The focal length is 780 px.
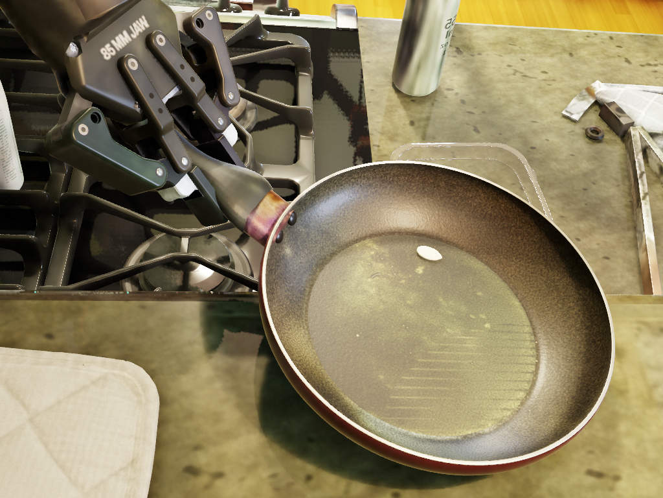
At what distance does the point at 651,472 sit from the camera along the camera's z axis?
1.415ft

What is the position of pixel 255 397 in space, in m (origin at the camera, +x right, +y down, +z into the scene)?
(-0.042, 0.083, 0.437)

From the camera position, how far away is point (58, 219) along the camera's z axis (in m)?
0.683

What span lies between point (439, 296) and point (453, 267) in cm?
2.6

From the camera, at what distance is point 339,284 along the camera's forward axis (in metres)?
0.470

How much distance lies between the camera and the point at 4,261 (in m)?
0.685

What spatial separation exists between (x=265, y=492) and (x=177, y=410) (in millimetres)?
67

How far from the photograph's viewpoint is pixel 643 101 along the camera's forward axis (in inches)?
35.55

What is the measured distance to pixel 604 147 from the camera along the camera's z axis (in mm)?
869

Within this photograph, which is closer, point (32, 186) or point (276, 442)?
point (276, 442)

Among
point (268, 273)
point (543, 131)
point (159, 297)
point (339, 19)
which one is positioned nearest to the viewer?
point (268, 273)

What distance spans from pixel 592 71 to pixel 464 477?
0.685 metres

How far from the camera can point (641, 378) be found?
0.471 m

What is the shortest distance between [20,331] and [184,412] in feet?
0.357

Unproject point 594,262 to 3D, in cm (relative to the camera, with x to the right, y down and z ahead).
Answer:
(25.5, 1.3, 75.9)

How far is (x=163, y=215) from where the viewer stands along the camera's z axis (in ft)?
2.420

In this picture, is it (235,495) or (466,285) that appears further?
(466,285)
